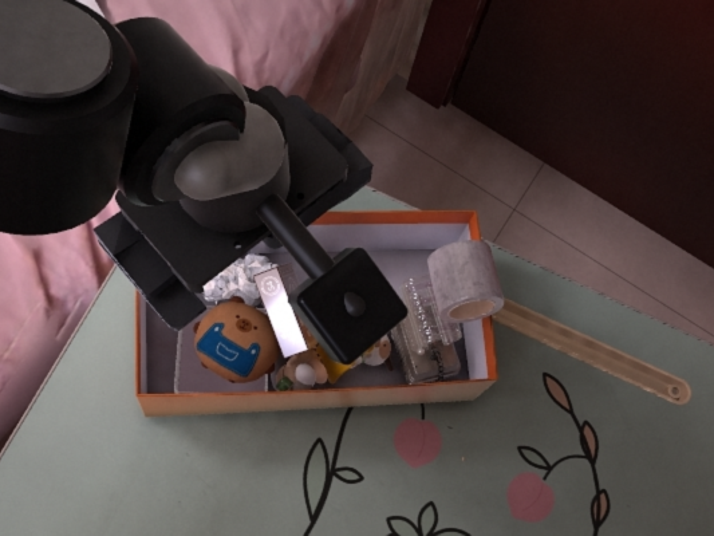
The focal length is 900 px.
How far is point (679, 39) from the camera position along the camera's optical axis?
106.2 centimetres

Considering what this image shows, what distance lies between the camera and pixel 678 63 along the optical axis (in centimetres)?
109.2

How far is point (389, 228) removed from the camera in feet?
2.222

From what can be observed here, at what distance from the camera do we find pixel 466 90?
1370mm

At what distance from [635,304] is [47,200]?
1175mm

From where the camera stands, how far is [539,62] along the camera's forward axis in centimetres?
123.0

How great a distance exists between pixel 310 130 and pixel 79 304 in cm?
38.1

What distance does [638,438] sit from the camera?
27.10 inches

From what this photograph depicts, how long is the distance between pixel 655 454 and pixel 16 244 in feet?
1.777

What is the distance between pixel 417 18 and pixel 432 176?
0.238 metres

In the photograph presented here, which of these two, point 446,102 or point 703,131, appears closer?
point 703,131

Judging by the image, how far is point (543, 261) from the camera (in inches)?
53.09

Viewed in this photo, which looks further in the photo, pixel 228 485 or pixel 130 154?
pixel 228 485

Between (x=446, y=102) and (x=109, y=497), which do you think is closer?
(x=109, y=497)

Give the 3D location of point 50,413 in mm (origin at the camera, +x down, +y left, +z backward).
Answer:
(103, 216, -639)

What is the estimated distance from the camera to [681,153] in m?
1.213

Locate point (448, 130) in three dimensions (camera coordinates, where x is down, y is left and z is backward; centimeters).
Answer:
(-21.6, -14.3, -141.1)

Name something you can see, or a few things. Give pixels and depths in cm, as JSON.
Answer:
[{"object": "brown plush capybara", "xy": [233, 323], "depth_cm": 61.7}]
